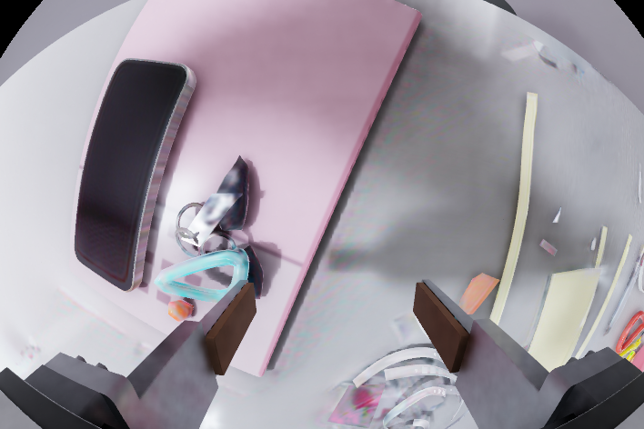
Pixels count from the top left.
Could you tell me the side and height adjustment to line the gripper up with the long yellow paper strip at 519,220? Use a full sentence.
Before approaching the long yellow paper strip at 519,220, the arm must first move 13.8 cm to the right and 3.2 cm up.

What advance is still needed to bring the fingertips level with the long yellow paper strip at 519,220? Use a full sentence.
The axial distance from the jaws to the long yellow paper strip at 519,220 is 5.2 cm.

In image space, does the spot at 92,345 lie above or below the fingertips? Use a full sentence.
The spot at 92,345 appears below the fingertips in the picture.

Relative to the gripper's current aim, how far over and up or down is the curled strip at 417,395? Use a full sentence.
The alignment correction needed for the curled strip at 417,395 in the end effector's frame is 6.6 cm to the right and 10.3 cm down.

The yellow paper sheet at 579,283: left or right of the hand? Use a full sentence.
Relative to the gripper, the yellow paper sheet at 579,283 is on the right.

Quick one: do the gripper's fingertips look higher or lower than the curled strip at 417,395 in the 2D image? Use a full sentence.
In the 2D image, the gripper's fingertips appear higher than the curled strip at 417,395.

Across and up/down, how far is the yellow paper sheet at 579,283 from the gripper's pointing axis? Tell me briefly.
Go 24.3 cm to the right and 2.4 cm down.

